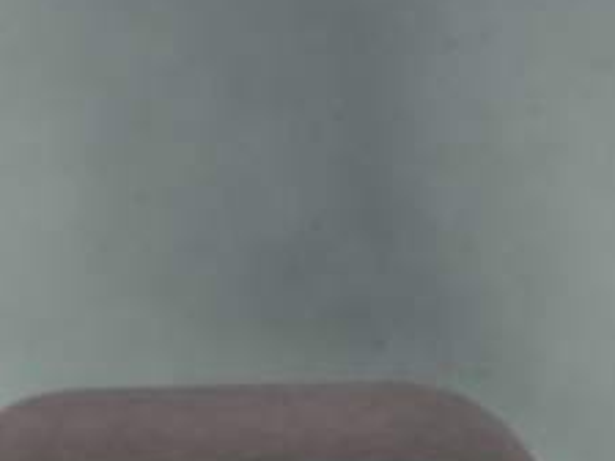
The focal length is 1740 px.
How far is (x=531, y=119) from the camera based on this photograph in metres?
0.317

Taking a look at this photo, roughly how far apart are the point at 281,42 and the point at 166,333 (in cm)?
8.5

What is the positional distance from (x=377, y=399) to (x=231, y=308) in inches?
6.94

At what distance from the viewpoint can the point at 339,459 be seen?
17.5 centimetres

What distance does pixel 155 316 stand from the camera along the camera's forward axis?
0.358 metres

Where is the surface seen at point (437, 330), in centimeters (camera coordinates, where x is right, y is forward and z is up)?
(2.7, 36.3, -2.1)

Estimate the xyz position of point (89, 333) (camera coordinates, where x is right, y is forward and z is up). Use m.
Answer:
(-0.045, 0.362, -0.021)

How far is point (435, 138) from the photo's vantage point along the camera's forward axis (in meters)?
0.320

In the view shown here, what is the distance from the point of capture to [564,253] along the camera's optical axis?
1.134ft

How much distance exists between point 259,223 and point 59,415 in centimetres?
15.9

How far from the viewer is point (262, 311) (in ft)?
1.172

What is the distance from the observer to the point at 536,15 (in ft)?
0.977

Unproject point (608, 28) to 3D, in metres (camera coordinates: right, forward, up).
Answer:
(0.052, 0.301, 0.035)

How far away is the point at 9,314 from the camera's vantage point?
0.356 metres

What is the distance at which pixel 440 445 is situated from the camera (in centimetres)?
17.7
